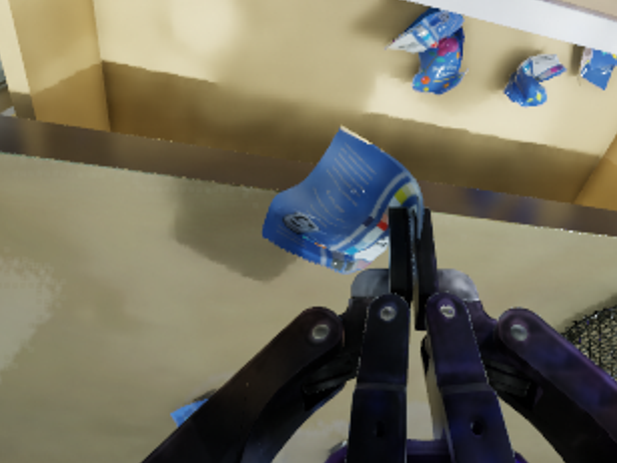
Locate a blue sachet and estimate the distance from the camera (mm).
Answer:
(335, 207), 141 mm

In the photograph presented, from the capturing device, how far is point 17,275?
30.0cm

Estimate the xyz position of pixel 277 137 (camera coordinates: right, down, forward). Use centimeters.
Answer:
(-2.3, -10.4, 39.9)

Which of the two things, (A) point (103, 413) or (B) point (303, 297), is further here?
(A) point (103, 413)

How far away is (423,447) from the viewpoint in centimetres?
8.7

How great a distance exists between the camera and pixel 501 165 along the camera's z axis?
0.398 meters

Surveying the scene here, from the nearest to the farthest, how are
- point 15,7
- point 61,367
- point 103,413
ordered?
point 15,7, point 61,367, point 103,413

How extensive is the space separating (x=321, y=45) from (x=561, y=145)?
0.290m

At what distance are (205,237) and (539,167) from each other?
1.209ft

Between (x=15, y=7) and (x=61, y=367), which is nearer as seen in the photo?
(x=15, y=7)

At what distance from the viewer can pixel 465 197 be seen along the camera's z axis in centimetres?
26.2

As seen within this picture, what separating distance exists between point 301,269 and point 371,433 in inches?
7.95

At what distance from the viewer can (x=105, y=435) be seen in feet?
1.453

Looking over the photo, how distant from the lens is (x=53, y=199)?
256 millimetres

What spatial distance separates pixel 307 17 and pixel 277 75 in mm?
61

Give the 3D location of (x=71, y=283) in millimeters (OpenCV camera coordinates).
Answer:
(-148, 27, 303)

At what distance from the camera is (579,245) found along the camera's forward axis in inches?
10.04

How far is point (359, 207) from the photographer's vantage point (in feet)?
0.461
